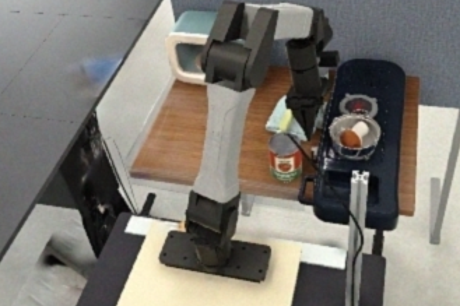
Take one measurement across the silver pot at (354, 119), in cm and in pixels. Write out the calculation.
Physical size ≈ 10.3 cm
Edge pixels: (333, 145), (377, 123)
Size in the image = √((377 - 333)² + (145 - 123)²) = 49 px
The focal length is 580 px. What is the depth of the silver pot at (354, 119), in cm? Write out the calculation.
Depth = focal length × physical size / size in the image = 580 × 10.3 / 49 = 121.9 cm
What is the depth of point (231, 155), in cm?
93.8
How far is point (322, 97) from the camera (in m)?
1.140
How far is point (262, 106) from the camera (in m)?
1.364
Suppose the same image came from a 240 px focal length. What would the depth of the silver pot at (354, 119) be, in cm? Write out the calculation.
Depth = focal length × physical size / size in the image = 240 × 10.3 / 49 = 50.4 cm
